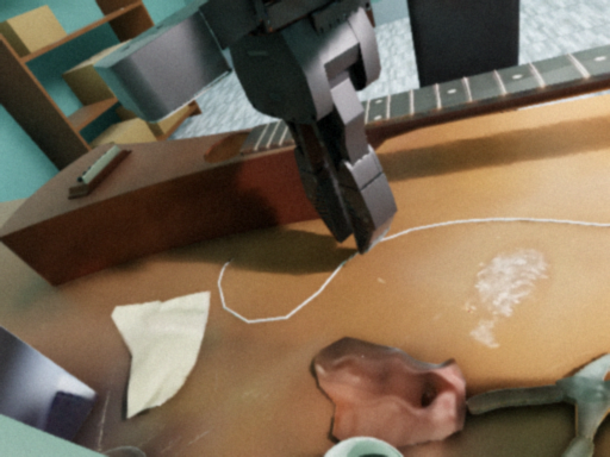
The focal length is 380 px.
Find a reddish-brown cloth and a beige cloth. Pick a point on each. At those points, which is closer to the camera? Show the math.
Reddish-brown cloth: pixel (354, 376), depth ≈ 25.4 cm
Beige cloth: pixel (160, 355), depth ≈ 32.9 cm
Compare the depths: 25.4 < 32.9
Closer: reddish-brown cloth
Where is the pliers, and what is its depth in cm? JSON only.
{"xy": [595, 399], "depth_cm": 19.8}
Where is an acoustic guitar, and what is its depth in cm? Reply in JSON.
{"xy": [235, 168], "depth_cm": 37.6}
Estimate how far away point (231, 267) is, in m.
0.40
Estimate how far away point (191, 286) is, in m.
0.39
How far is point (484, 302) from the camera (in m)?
0.27
